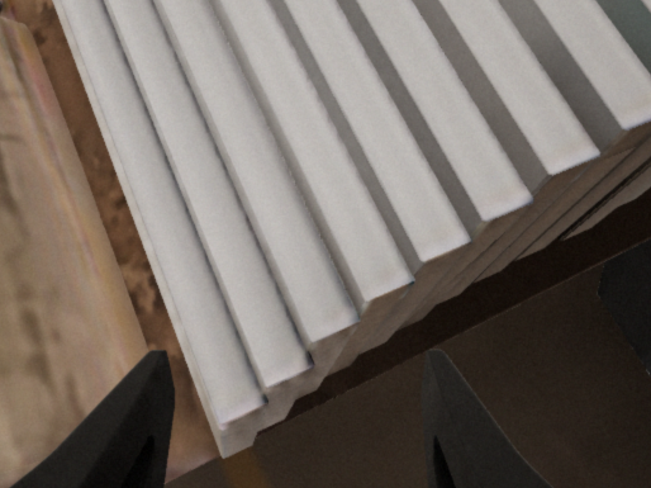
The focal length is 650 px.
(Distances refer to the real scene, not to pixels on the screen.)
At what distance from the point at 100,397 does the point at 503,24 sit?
224 millimetres

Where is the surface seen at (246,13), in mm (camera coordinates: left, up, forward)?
(23, 67, 183)

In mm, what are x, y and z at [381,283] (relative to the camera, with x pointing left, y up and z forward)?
(-14, -9, 158)

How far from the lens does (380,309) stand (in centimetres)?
17.4

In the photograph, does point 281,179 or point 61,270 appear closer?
point 281,179

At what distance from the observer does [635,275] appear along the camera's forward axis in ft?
2.442

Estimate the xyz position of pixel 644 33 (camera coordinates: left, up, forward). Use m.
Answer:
(-0.068, 0.045, 0.135)

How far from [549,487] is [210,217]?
12.2cm

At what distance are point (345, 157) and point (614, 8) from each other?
0.238ft

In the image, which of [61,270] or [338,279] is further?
[61,270]

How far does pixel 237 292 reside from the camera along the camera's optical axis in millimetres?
175

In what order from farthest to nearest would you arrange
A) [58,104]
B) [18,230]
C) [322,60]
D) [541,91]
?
[58,104]
[18,230]
[322,60]
[541,91]

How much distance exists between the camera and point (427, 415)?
122 millimetres

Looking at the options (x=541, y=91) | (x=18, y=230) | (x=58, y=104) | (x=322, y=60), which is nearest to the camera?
(x=541, y=91)

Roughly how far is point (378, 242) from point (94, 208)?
0.726 ft

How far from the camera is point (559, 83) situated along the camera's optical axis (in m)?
0.145

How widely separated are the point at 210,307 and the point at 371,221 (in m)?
0.055

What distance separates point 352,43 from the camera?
0.170 meters

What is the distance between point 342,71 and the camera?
0.546 feet

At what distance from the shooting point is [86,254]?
1.042ft

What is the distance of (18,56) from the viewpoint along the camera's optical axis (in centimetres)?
35.4

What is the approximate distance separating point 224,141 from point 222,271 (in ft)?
0.119
